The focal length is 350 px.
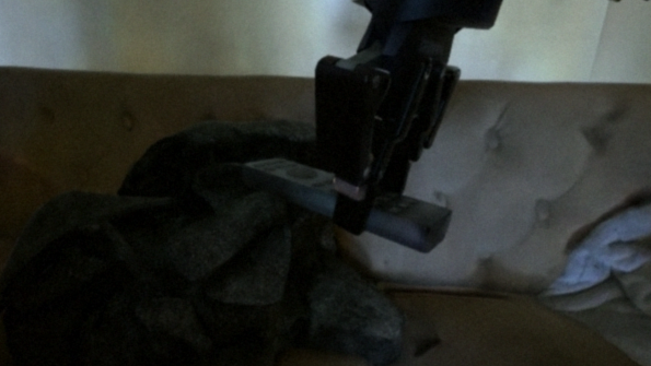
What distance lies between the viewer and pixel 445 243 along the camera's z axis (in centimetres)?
56.2

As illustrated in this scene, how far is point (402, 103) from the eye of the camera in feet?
0.595

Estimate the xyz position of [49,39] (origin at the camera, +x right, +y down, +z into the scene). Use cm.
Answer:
(-61.3, -31.9, 79.0)

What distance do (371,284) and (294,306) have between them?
10.4 cm

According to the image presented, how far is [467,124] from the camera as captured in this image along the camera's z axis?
559 millimetres

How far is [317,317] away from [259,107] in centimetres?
36.1

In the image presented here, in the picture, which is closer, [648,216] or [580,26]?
[648,216]

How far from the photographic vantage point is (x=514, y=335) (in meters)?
0.451

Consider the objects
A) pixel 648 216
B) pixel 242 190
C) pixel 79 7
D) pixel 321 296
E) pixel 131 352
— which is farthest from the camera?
pixel 79 7

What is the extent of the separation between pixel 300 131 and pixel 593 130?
1.502 feet

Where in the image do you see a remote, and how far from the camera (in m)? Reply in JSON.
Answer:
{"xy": [423, 228], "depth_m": 0.193}

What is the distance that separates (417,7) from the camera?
0.155 meters

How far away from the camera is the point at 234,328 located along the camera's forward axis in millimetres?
335

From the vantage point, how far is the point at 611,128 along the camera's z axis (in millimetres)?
539

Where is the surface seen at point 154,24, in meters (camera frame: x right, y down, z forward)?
(-0.361, -0.336, 0.749)

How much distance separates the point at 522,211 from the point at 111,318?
561 millimetres

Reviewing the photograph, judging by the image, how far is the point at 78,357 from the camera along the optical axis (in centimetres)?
32.5

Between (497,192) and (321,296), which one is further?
(497,192)
